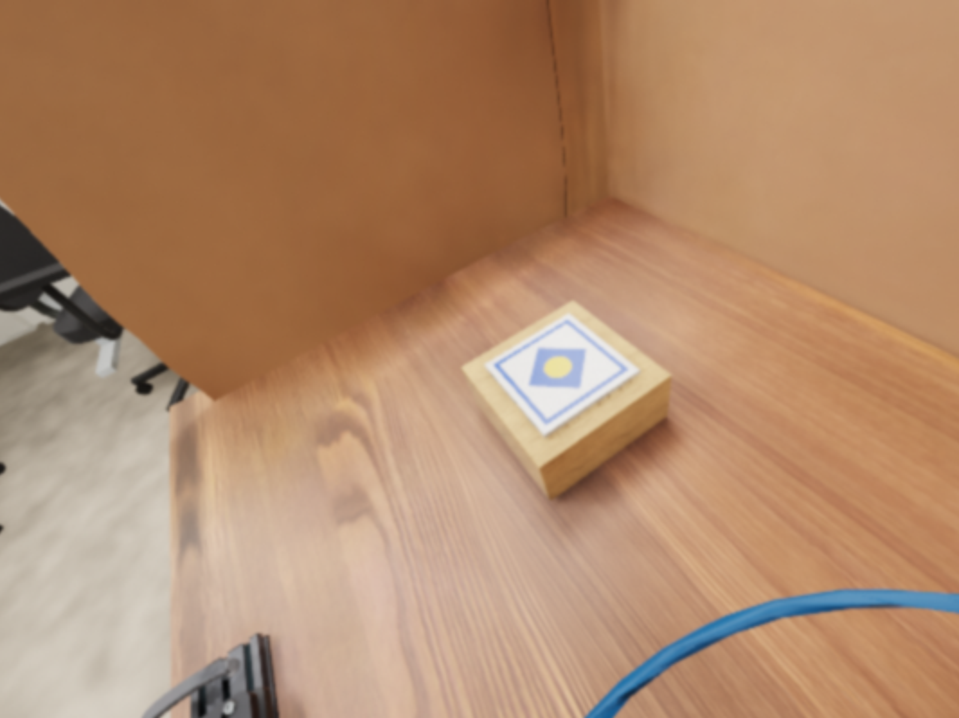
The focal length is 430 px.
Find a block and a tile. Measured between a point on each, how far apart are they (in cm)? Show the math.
Block: at (652, 391), depth: about 42.2 cm
Tile: at (578, 367), depth: about 44.8 cm
Offset across the image: about 7.3 cm
Depth offset = 44.8 - 42.2 = 2.6 cm
Straight-line distance = sqrt(offset across the image^2 + depth offset^2) = sqrt(7.3^2 + 2.6^2) = 7.7 cm
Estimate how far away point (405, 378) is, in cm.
59.9
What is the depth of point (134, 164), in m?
0.457
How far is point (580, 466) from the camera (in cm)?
43.0
